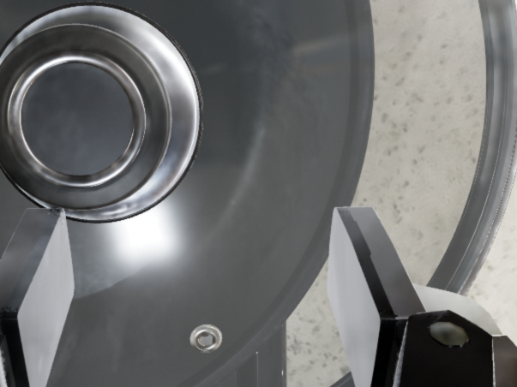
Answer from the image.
Q: Which one are the fingertips closer to: point (184, 150) or point (487, 282)?
[a] point (184, 150)
[b] point (487, 282)
A: [a] point (184, 150)
Q: Given the gripper's current pointing direction, how far ahead of the fingertips is point (501, 262)?
[a] 2 inches
[b] 4 inches
[c] 13 inches
[d] 7 inches
A: [d] 7 inches
Q: can u tell if point (501, 262) is left or right of gripper
[a] left
[b] right
A: [b] right
Q: vertical offset of point (501, 262) from the tool axis in the end effector's frame?
[a] down: 5 inches
[b] up: 5 inches
A: [a] down: 5 inches
